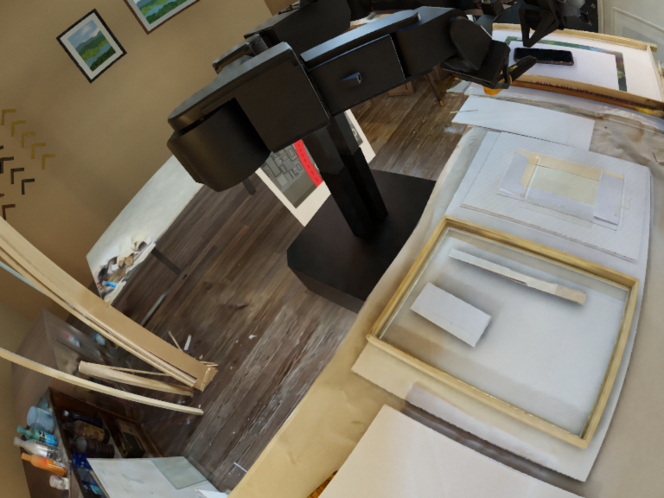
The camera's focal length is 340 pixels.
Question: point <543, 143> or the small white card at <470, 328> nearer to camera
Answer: The small white card at <470, 328>

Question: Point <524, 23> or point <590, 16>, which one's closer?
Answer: Point <590, 16>

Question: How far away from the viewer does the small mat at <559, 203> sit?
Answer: ~416 mm

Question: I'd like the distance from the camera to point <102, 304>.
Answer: ~1145 mm

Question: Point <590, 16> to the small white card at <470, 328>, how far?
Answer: ~535 mm

